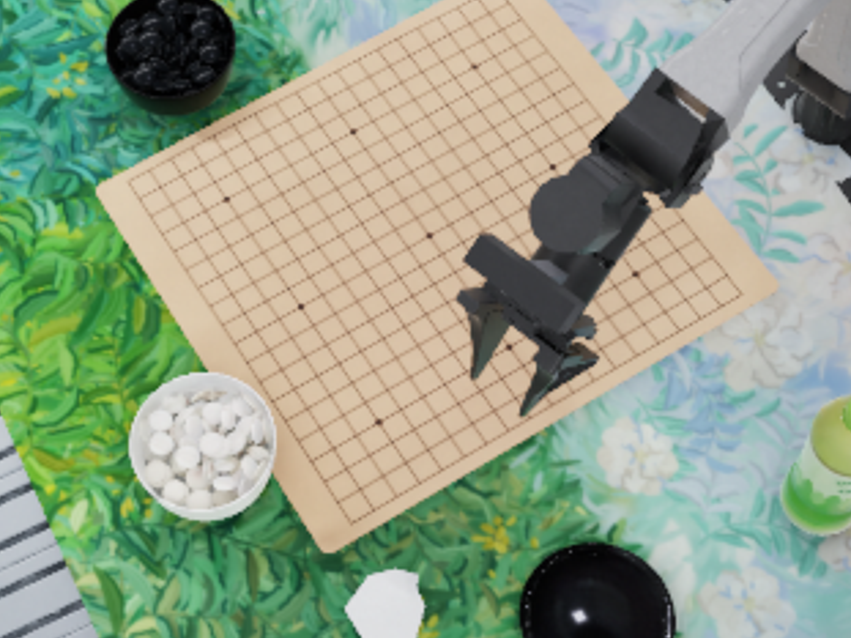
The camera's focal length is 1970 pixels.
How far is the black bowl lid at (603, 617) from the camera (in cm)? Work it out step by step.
Actual size ≈ 13.0 cm
Endpoints: (519, 617), (675, 617)
Size in pixels = 675 - 519 = 156 px
Distance = focal length × actual size / size in pixels = 1970 × 13.0 / 156 = 164.2 cm
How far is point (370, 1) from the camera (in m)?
2.002
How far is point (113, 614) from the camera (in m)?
1.715
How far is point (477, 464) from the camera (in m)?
1.752
